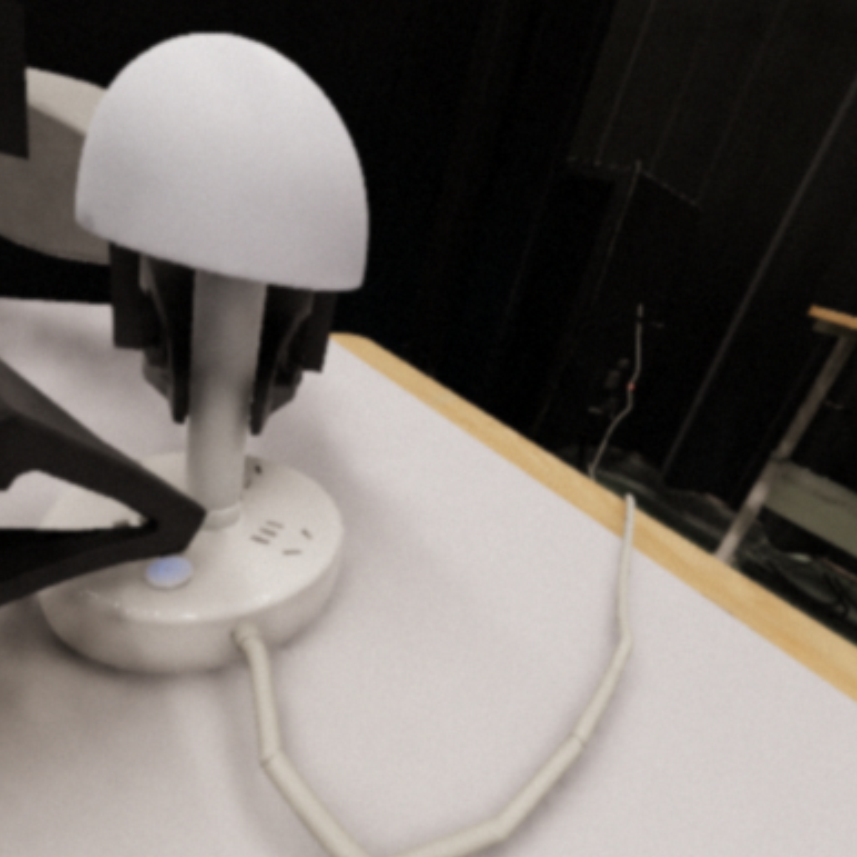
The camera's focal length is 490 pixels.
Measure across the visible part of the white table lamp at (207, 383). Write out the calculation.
Physical size ≈ 19.7 cm
Edges: (180, 672), (240, 37)
Size in pixels = √((240 - 180)² + (672 - 37)²) = 638 px
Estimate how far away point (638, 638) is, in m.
0.258
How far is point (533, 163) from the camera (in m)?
1.339
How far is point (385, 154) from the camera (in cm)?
131.0
